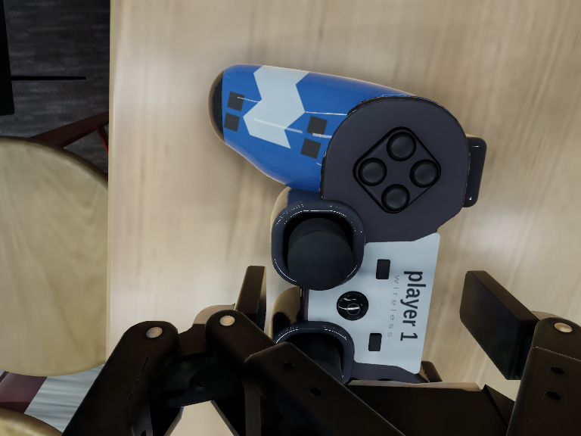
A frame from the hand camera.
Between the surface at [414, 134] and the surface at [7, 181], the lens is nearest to the surface at [414, 134].
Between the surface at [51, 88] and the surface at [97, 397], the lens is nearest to the surface at [97, 397].
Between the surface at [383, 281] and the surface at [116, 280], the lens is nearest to the surface at [383, 281].
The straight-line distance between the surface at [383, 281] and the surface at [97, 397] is 9 centimeters.
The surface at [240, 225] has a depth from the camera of 17 centimeters.
